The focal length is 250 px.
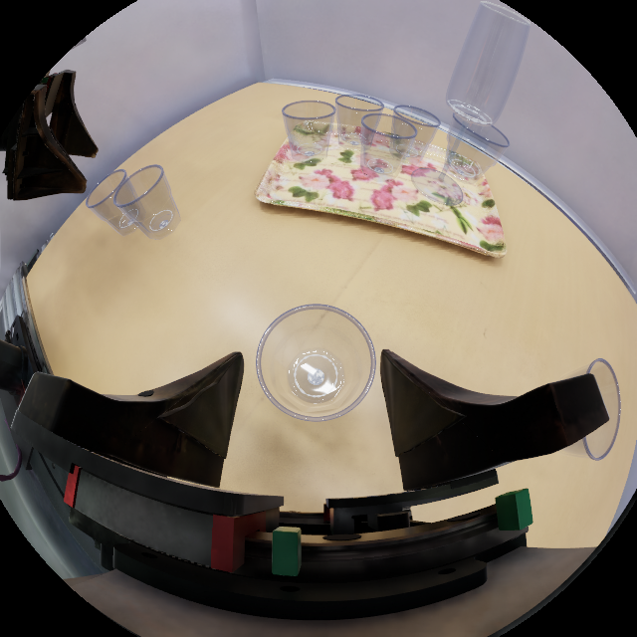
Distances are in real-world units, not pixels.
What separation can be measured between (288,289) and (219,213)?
133mm

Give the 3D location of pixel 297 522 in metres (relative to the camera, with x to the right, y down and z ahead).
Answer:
(-0.009, 0.084, 0.081)

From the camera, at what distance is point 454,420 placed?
0.202 feet

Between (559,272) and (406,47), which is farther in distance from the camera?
(406,47)

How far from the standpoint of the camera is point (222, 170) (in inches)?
11.36

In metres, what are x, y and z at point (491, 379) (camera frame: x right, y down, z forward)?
(0.163, 0.058, 0.194)

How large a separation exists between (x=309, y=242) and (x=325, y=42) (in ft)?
1.85

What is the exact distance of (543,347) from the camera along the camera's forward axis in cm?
20.4

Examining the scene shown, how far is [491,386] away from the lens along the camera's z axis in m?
0.19

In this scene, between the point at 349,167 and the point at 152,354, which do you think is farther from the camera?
the point at 349,167

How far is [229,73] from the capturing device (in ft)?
1.31

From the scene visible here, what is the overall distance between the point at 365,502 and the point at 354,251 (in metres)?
0.22

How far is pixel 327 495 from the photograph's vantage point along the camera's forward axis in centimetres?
16.3

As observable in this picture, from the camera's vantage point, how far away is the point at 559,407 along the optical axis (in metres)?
0.03

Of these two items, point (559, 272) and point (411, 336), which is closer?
point (411, 336)

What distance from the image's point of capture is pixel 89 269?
0.772 feet

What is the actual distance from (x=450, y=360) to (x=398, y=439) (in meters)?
0.12
